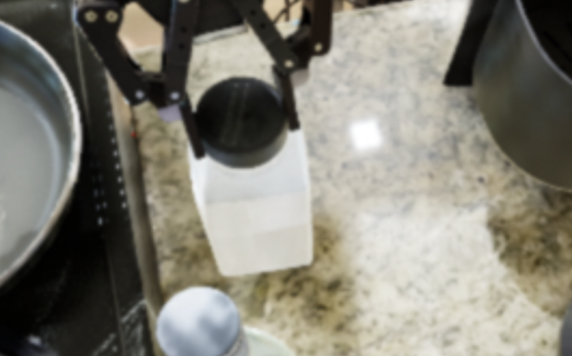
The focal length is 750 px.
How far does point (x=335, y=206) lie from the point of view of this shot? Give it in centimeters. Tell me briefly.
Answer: Roughly 63.2 cm.
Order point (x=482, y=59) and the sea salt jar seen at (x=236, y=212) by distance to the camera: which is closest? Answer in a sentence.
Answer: The sea salt jar seen at (x=236, y=212) is in front.
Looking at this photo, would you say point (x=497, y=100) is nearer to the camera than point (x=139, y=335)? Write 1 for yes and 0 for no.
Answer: 0
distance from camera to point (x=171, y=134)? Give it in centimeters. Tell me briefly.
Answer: Roughly 67.4 cm from the viewpoint.
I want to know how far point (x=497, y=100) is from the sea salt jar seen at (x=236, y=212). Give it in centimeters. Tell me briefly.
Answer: 25.0 cm or so.
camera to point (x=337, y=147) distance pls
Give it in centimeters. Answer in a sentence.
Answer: I'd say 66.0 cm.
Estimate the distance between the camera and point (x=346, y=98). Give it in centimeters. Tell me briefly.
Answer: 68.6 cm from the camera.
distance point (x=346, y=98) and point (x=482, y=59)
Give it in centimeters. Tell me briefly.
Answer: Best guess: 12.8 cm.
